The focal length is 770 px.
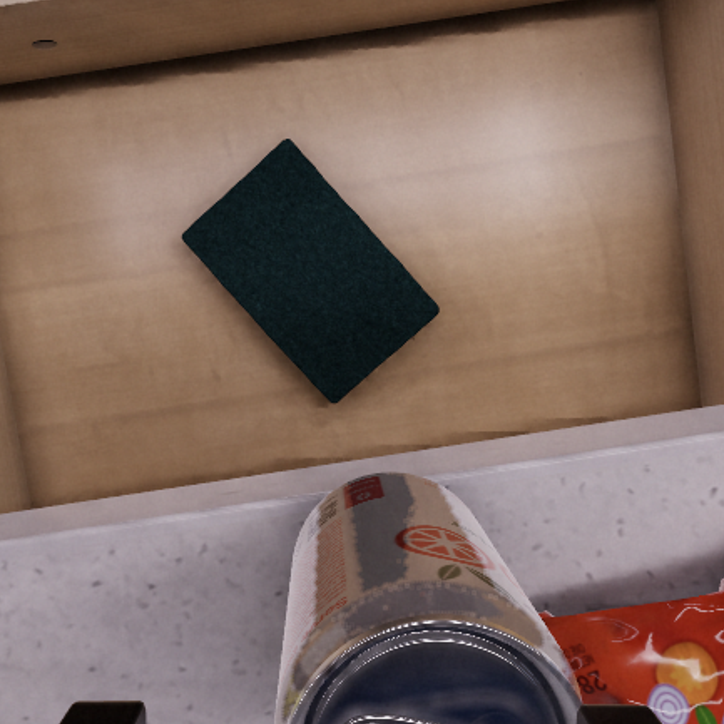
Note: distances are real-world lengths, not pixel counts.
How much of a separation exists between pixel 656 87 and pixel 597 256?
8.6 cm

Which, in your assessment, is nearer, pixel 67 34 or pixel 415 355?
pixel 67 34

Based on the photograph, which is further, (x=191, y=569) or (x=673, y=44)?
(x=673, y=44)

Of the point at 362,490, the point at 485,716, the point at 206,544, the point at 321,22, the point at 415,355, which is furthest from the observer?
the point at 415,355

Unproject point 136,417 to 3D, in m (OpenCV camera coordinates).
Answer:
(-0.113, 0.027, 0.381)

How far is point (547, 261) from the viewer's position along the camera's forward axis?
384mm

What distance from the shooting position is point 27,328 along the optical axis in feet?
1.228

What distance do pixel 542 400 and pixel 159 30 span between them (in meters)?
0.248

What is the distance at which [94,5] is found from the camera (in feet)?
0.947

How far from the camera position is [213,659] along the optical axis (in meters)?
0.237

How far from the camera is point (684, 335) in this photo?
1.282 ft

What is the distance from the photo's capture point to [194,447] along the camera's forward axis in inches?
15.12

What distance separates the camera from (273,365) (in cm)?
38.2

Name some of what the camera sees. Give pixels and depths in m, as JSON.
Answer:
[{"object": "dark green sponge", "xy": [273, 216], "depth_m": 0.359}]

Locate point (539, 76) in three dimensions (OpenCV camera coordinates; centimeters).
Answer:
(8.5, -13.8, 37.5)

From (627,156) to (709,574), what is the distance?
0.217m

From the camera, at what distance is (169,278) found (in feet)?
1.231

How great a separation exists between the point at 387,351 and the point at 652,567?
0.163 meters
